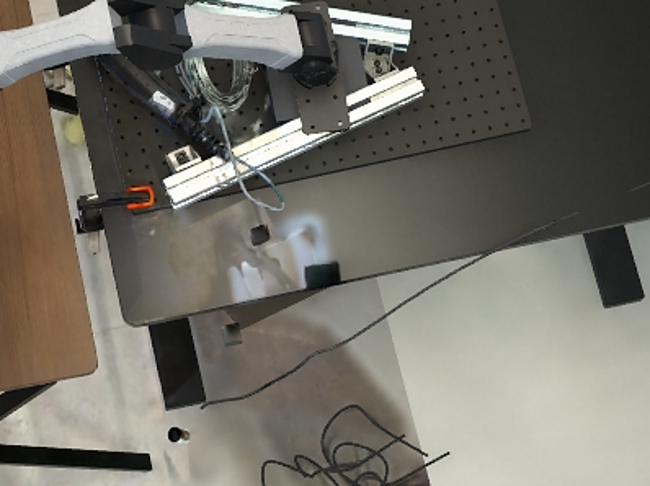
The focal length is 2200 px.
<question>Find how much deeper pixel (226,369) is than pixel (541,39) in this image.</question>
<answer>0.59 m</answer>
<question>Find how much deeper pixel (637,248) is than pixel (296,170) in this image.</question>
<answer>0.81 m</answer>
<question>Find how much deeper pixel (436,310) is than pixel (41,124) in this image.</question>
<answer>0.71 m</answer>
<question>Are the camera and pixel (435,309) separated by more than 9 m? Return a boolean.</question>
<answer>false</answer>
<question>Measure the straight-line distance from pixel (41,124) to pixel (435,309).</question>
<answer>0.98 m</answer>
